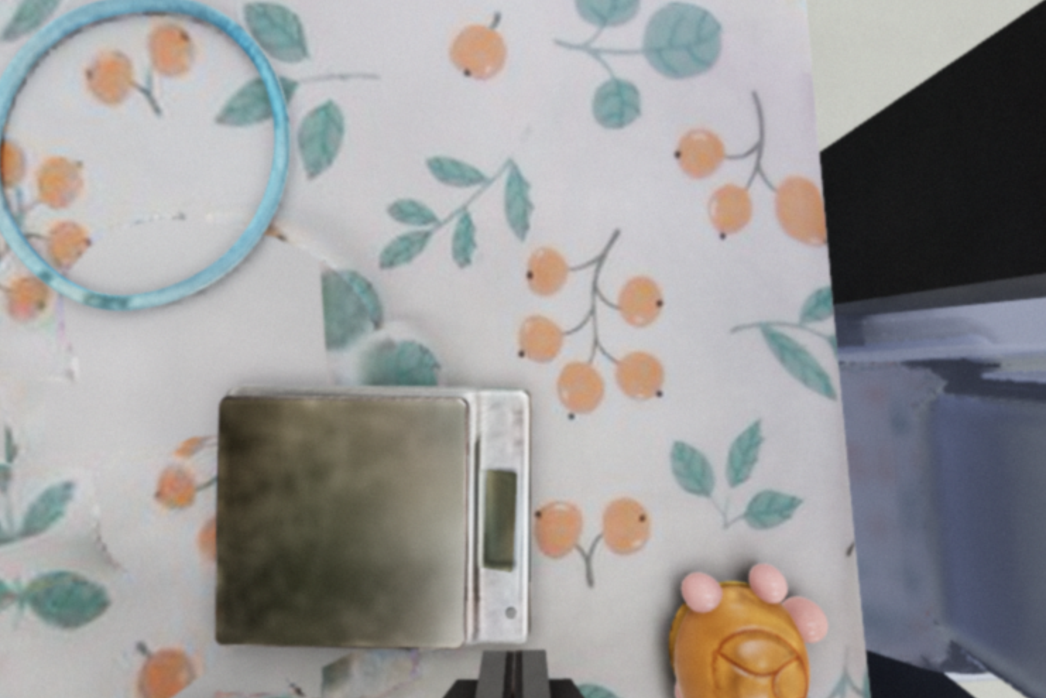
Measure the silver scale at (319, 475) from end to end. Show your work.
Real span ≈ 12.5 cm
Edges: (216, 516), (532, 518)
Apparent span = √((532 - 216)² + (518 - 516)²) = 316 px
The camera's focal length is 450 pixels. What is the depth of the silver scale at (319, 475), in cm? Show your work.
Distance = focal length × real span / apparent span = 450 × 12.5 / 316 = 17.8 cm
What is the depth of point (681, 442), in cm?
19.2
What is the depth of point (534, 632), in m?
0.19
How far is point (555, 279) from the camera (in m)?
0.19
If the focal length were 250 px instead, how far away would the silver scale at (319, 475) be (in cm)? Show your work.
Distance = focal length × real span / apparent span = 250 × 12.5 / 316 = 9.9 cm
